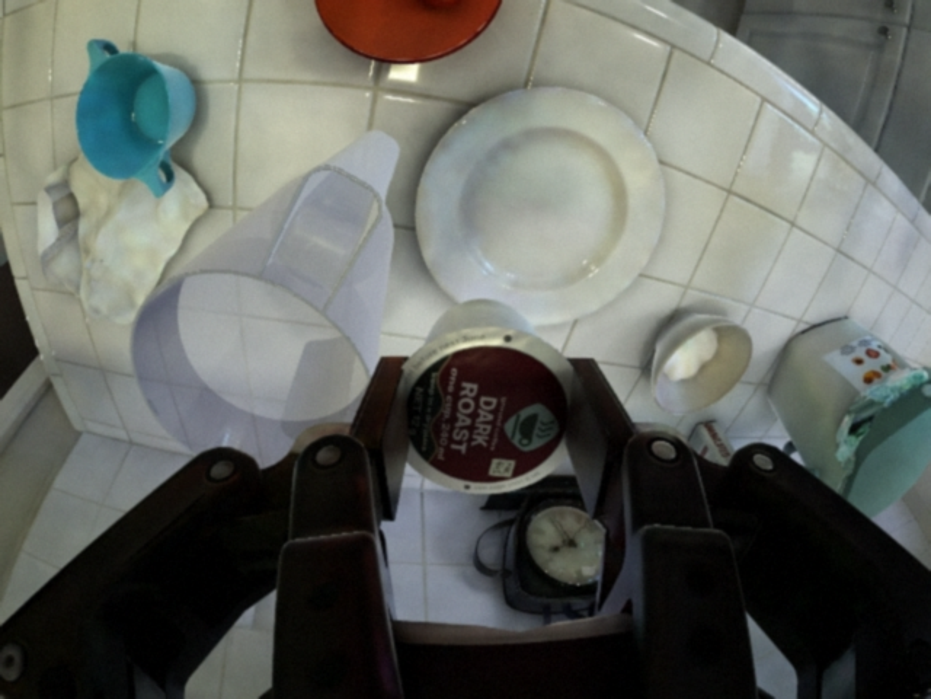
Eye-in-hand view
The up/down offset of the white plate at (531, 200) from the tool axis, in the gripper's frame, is 1.3 in up.
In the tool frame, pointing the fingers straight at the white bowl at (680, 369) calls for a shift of 9.4 in to the right and 5.7 in down.
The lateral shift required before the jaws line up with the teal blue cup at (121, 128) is 11.5 in to the left.
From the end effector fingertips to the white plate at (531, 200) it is 10.2 in.
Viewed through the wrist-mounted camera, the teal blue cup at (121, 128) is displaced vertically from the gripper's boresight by 5.0 in up.
